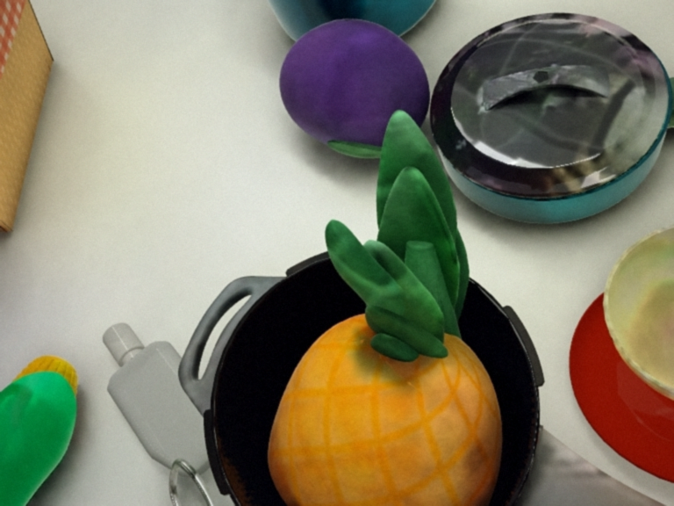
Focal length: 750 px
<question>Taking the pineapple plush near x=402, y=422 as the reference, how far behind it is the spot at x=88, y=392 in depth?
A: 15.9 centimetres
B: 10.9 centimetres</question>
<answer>A</answer>
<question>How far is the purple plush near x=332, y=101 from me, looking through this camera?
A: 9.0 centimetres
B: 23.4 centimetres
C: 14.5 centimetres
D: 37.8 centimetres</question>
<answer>D</answer>
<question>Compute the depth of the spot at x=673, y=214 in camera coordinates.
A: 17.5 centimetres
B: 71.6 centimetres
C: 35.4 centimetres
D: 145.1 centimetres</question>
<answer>C</answer>
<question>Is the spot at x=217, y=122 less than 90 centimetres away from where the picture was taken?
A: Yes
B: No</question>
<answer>A</answer>
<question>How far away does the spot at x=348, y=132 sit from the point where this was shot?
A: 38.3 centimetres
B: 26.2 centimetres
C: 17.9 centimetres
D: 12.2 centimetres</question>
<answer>A</answer>
